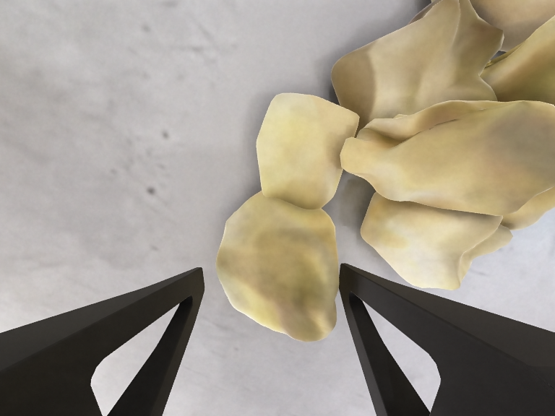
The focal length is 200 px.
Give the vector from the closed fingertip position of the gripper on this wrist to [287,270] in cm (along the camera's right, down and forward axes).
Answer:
(0.8, -0.9, -1.9)

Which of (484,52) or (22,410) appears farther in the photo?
(484,52)

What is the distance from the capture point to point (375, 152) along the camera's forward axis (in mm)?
67

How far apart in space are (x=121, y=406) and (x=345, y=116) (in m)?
0.130

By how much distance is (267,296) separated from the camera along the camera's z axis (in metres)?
0.094

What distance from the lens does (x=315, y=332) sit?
3.47 inches

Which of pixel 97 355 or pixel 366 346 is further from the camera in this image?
pixel 366 346

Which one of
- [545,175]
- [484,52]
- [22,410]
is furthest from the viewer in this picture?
[484,52]

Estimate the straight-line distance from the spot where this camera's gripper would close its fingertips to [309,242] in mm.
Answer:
37

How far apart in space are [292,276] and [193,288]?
0.152 ft

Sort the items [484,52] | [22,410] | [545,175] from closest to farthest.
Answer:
[22,410], [545,175], [484,52]

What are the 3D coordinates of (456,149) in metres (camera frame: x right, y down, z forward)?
(0.058, -0.019, 0.066)

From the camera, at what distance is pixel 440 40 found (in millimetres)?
71

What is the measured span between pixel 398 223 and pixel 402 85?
0.058 metres

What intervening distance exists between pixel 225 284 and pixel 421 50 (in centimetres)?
12.9

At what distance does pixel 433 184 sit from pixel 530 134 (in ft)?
0.083

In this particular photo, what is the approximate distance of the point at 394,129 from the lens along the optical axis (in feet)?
0.227

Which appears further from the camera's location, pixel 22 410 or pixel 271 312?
pixel 271 312

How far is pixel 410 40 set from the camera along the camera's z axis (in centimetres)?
7.4

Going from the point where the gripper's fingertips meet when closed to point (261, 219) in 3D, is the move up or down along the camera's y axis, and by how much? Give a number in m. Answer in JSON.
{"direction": "up", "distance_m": 0.030}

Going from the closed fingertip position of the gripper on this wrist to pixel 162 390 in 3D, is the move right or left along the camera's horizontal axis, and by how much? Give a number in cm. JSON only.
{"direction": "left", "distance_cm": 3.7}

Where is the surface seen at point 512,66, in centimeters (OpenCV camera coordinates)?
(8.6, -5.2, 7.4)

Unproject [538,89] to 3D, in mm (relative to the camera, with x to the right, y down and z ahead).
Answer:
(86, -39, 66)

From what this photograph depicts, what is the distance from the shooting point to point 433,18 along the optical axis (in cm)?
6.9

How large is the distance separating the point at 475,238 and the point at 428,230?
1.7cm

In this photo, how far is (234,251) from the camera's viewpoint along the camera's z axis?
93mm

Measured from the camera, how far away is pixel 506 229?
0.097 m
